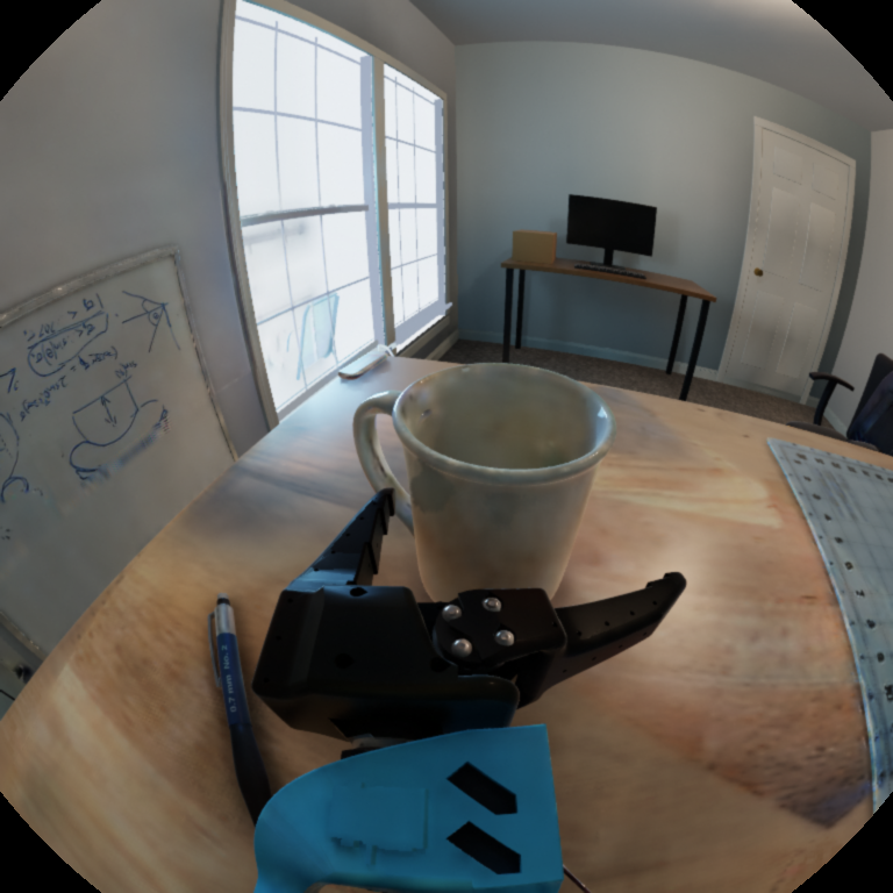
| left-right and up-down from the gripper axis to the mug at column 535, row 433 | Right 5 cm / up 2 cm |
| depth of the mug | 18 cm |
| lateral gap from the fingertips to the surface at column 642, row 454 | Right 16 cm |
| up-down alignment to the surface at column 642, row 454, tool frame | Down 5 cm |
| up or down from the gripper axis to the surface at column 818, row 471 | Down |
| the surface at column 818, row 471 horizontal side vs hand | Right |
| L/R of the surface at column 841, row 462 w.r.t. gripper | Right |
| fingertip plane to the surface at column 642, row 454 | 10 cm |
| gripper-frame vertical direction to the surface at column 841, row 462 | Down |
